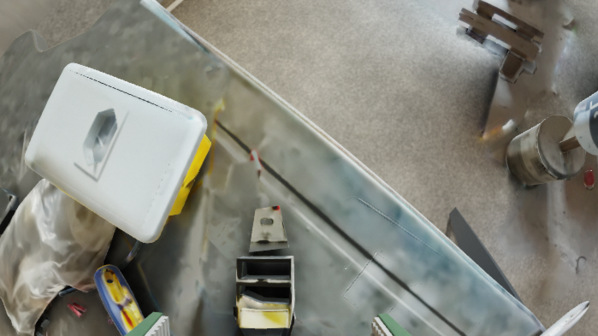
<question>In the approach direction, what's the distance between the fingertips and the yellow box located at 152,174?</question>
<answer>approx. 2.1 cm</answer>
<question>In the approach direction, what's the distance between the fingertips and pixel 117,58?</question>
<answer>approx. 10.2 cm</answer>
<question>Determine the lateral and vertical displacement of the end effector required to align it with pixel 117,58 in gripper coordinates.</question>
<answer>13.0 cm left and 16.9 cm up</answer>
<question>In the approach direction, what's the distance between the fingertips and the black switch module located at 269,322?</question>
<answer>approx. 3.3 cm</answer>
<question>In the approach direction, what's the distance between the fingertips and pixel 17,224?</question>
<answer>approx. 7.3 cm</answer>
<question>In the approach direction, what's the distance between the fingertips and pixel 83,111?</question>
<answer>approx. 3.5 cm</answer>
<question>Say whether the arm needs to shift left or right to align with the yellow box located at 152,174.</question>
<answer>left</answer>
